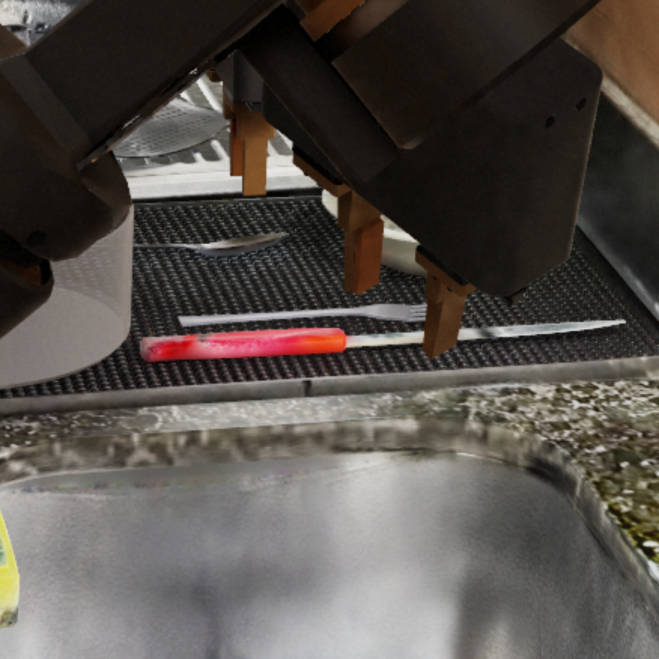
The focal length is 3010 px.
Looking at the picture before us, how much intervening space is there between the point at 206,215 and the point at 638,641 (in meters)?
0.542

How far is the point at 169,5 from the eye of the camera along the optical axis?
70.8 centimetres

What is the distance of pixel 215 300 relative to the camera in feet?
6.049

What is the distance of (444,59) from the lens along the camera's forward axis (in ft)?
2.278

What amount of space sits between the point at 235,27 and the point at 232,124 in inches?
42.43

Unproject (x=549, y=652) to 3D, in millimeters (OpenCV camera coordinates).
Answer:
(124, 181, 1689)

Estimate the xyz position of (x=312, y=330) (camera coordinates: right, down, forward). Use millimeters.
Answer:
(-10, 0, 1769)

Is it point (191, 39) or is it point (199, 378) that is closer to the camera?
point (191, 39)

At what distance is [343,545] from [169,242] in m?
0.286

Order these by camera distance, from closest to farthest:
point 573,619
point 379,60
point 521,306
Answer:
point 379,60 < point 573,619 < point 521,306

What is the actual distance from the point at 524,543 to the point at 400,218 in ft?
1.979

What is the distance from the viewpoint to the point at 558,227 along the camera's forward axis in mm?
1112

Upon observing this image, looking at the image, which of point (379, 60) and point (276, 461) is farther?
point (276, 461)

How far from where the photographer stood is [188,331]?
1794mm

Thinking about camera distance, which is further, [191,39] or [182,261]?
[182,261]

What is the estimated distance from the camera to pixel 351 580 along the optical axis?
5.730ft

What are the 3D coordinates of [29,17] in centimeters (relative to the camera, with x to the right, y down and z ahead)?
(-23.3, -24.2, 234.7)

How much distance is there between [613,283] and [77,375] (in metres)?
0.373

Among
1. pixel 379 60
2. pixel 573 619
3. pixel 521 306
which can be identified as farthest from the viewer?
pixel 521 306

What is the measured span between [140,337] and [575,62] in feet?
2.421

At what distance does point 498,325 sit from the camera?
1.814 meters

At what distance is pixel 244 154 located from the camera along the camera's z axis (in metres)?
1.753

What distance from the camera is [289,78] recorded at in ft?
2.381
